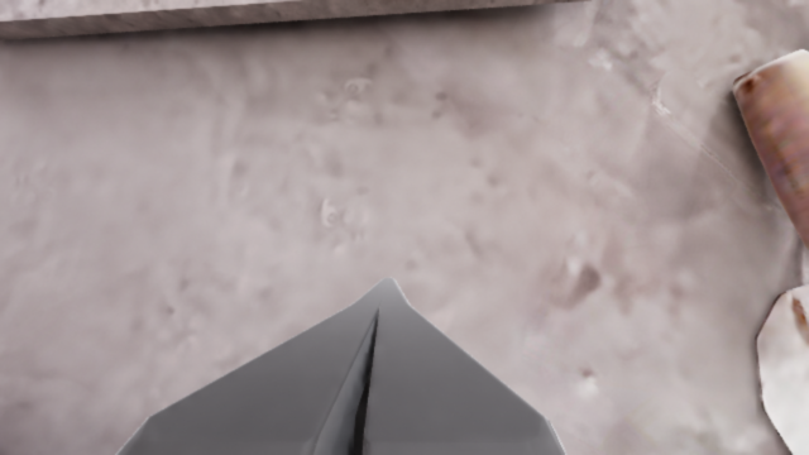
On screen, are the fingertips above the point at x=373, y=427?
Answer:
Yep.
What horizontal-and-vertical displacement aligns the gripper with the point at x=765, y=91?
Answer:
Approximately 23.2 centimetres right and 8.0 centimetres up.
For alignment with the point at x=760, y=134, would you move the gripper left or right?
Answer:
Right.
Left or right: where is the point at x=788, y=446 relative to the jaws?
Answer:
Easy: right.
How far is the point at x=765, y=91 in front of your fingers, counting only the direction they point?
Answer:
That'd be 9.7 centimetres.
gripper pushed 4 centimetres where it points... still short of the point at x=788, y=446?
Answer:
Nope
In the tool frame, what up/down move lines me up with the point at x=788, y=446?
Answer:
You'd move 15.8 centimetres down.
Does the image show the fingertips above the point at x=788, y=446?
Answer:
Yep.
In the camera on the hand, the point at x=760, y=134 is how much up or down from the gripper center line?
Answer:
Approximately 5.4 centimetres up.
